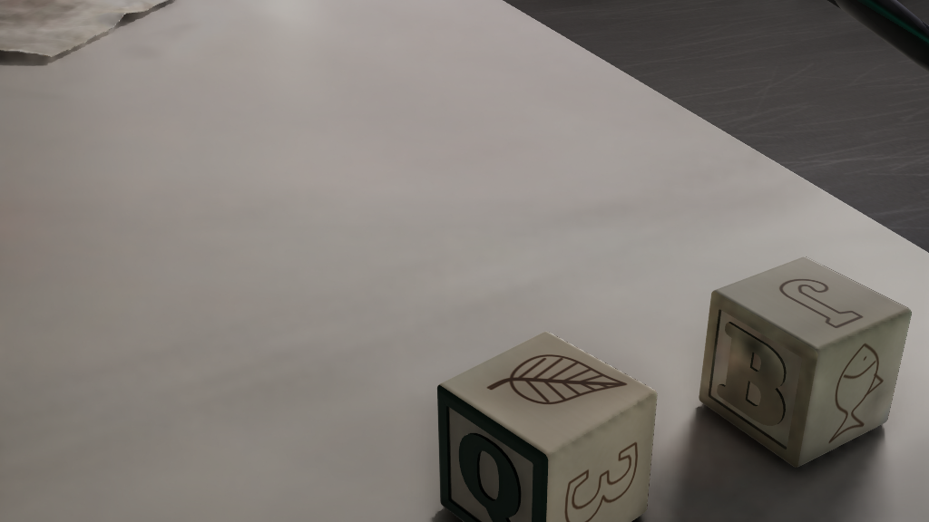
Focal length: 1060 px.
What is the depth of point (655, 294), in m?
0.294
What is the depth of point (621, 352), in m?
0.268
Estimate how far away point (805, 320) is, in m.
0.222
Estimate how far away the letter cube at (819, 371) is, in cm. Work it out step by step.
Physical size ≈ 4.5 cm
Endpoints: (708, 316), (890, 407)
Size in the image = sqrt((890 - 708)^2 + (407 - 316)^2) = 203 px
Depth = focal length * physical size / size in the image = 1060 * 4.5 / 203 = 23.5 cm
